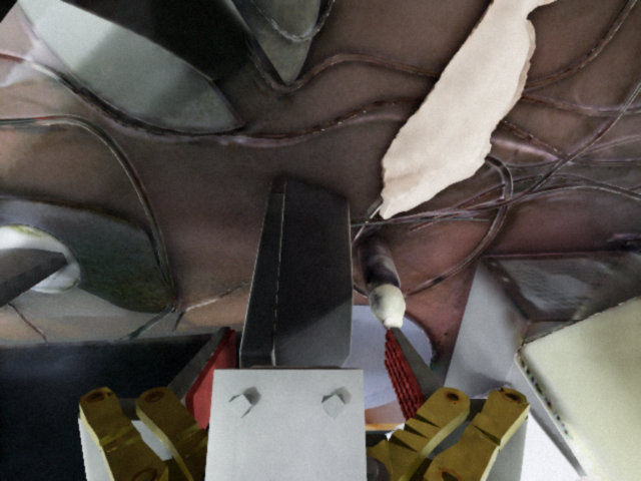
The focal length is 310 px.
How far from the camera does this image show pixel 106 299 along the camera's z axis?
0.37 m

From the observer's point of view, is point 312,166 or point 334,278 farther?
point 312,166

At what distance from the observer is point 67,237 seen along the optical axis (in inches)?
12.80

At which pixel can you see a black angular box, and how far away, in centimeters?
(299,300), 15.9 centimeters

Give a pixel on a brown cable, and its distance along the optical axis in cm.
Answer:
(375, 105), 26.5 cm

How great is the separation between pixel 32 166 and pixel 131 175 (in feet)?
0.32

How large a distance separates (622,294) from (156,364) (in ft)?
1.44

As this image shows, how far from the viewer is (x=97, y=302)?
38.5cm

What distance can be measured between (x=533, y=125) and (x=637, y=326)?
0.597ft

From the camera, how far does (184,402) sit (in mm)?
112

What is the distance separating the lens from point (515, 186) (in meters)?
0.31

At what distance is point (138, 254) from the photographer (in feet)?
1.10

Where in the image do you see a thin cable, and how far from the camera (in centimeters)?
(255, 58), 23.2 centimeters

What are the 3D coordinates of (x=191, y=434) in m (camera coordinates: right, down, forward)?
(-0.037, 0.056, 0.088)

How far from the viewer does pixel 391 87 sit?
26.3 centimetres

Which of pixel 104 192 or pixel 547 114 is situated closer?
pixel 547 114

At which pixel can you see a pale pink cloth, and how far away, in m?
[468,100], 0.242 m

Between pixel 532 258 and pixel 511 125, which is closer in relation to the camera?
pixel 511 125

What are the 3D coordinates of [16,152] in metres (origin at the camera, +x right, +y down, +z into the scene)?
(-0.286, -0.083, 0.288)

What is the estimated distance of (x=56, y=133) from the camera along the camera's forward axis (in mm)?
280
